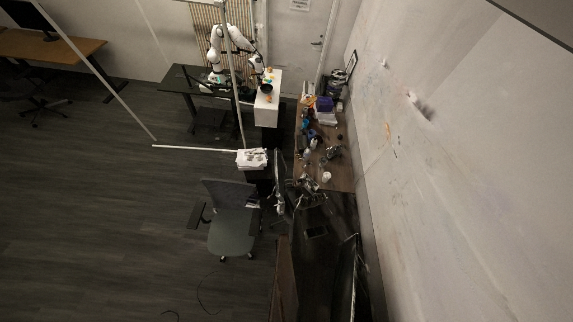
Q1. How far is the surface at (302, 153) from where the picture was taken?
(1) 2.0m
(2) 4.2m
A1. (1) 2.0m

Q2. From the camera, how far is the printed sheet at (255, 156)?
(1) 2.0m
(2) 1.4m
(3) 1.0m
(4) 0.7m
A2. (1) 2.0m

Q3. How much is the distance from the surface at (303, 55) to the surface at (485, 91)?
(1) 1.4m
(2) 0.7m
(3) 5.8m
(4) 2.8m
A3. (4) 2.8m

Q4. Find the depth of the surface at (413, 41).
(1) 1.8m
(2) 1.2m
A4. (2) 1.2m

